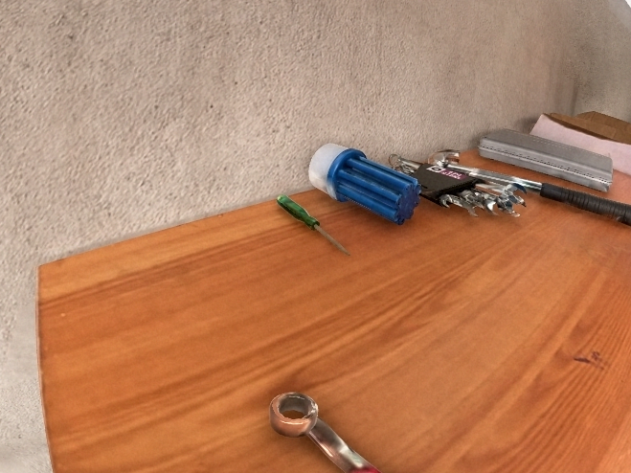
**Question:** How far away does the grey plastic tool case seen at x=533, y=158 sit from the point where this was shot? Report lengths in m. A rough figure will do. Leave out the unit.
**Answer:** 0.53

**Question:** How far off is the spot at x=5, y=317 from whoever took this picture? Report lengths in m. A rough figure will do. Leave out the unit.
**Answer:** 0.30

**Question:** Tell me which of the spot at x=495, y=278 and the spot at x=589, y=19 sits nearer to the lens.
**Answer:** spot at x=495, y=278

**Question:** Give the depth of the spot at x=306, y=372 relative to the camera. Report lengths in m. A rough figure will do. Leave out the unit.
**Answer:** 0.21

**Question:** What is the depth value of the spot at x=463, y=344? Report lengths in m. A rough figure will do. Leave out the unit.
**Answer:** 0.23

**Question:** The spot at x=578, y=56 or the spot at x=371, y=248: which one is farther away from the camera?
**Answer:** spot at x=578, y=56

